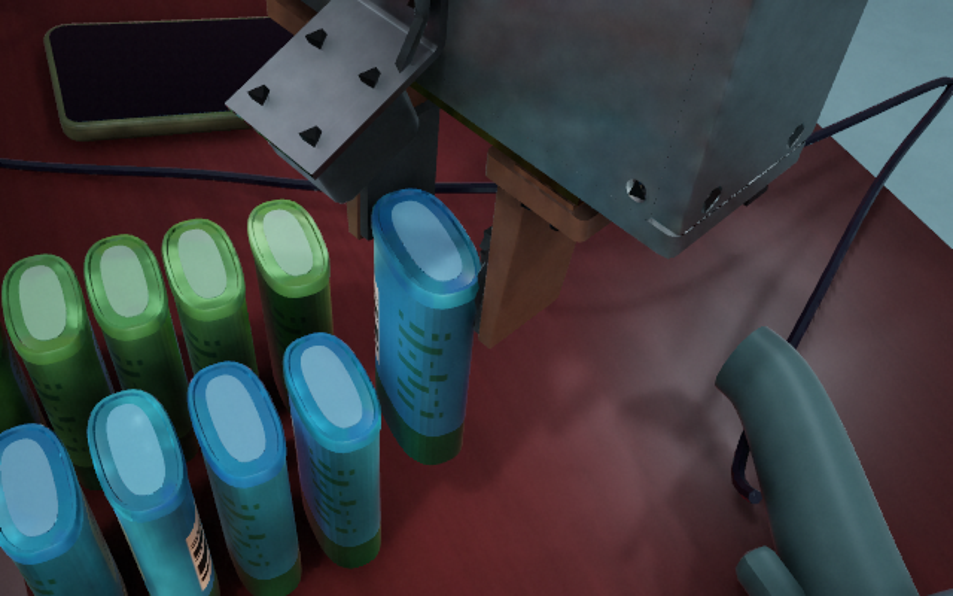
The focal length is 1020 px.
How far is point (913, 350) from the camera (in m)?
0.411
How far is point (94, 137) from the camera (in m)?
0.457
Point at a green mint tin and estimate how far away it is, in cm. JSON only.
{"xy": [219, 328], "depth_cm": 31.0}
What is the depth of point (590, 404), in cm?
38.4
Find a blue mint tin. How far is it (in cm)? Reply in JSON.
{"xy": [142, 502], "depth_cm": 26.1}
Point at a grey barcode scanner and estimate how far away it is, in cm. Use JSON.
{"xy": [803, 434], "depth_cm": 32.0}
